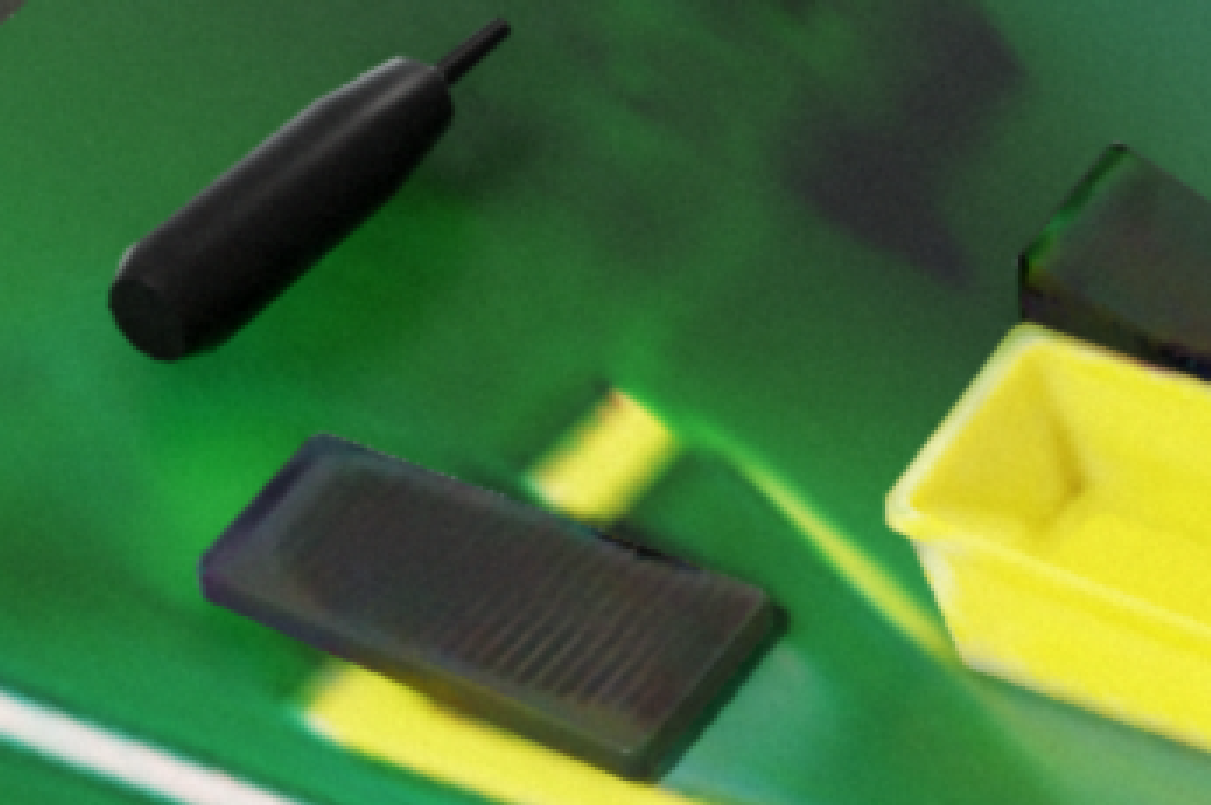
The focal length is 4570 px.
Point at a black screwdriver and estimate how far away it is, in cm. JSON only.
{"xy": [386, 127], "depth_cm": 151.7}
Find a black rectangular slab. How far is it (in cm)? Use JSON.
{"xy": [334, 554], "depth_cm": 138.7}
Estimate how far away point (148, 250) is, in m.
1.46
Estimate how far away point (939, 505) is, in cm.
135.0
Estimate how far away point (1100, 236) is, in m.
1.46
